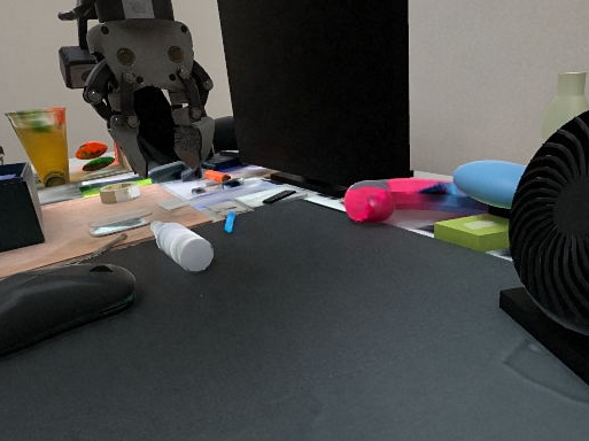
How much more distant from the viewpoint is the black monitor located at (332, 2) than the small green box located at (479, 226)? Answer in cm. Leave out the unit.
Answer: 9.0
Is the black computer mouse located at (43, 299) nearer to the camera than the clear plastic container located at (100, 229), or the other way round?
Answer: black computer mouse
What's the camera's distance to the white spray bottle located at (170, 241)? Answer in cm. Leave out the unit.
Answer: 36.1
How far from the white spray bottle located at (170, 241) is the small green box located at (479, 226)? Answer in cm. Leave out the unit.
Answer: 27.4
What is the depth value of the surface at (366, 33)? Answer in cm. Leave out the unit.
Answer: 41.3
